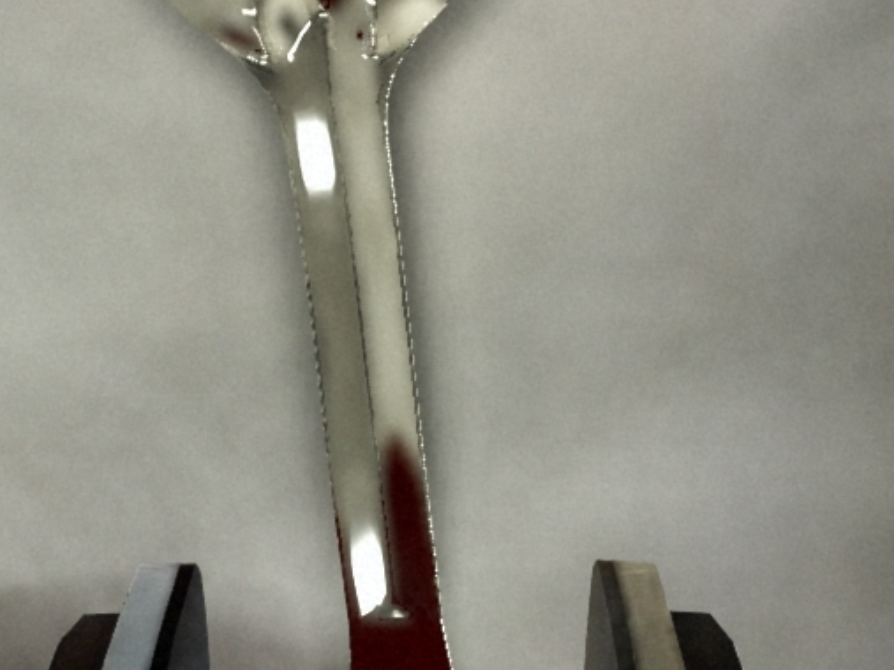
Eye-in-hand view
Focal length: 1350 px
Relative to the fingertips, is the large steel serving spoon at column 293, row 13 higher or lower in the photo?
higher

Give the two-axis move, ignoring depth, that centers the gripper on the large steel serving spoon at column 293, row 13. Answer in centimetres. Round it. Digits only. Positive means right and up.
(-2, 5)

